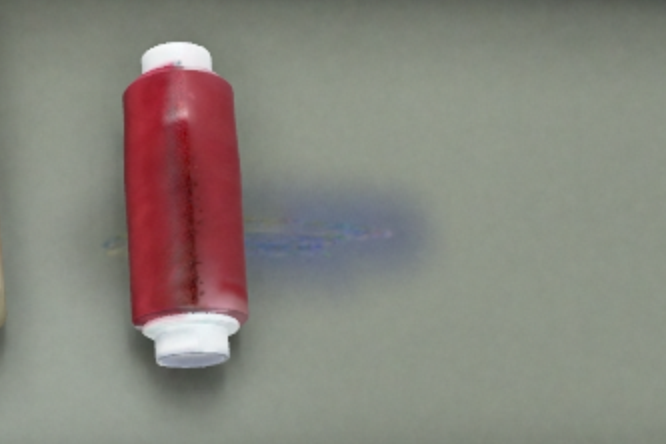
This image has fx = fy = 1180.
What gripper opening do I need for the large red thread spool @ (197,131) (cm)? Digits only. 2
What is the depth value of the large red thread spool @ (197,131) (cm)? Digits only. 21
